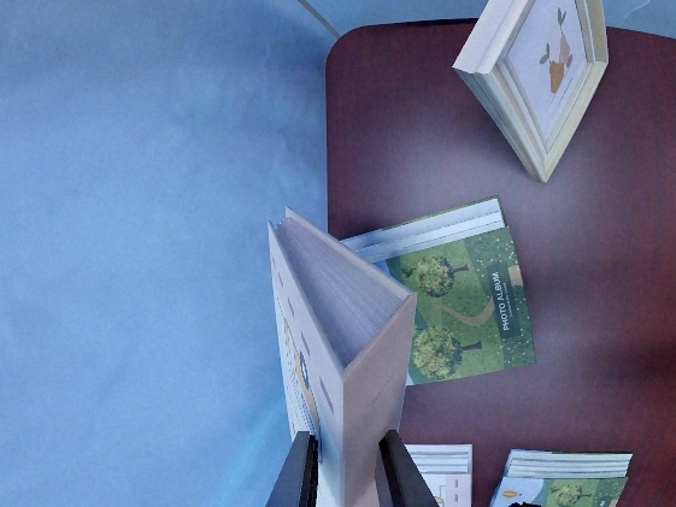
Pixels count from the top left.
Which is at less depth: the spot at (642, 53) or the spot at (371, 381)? The spot at (371, 381)
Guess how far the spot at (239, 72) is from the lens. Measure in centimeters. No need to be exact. 22 cm
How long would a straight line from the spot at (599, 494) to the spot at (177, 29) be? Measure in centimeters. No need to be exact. 61 cm
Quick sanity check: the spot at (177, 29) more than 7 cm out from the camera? Yes
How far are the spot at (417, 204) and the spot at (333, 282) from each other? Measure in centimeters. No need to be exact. 24 cm
